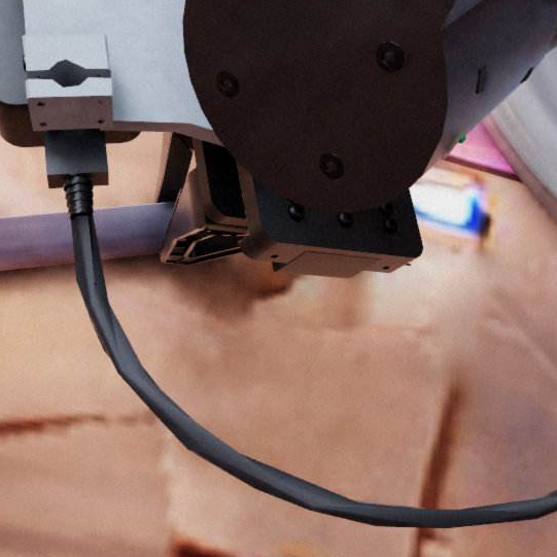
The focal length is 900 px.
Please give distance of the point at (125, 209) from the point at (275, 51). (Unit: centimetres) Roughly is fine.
19 centimetres
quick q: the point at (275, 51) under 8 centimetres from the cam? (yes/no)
no
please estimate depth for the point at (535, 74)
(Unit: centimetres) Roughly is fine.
42 centimetres
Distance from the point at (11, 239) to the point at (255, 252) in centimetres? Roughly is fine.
12 centimetres
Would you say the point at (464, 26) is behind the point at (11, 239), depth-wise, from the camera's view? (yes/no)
no
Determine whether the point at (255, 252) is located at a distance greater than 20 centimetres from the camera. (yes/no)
yes
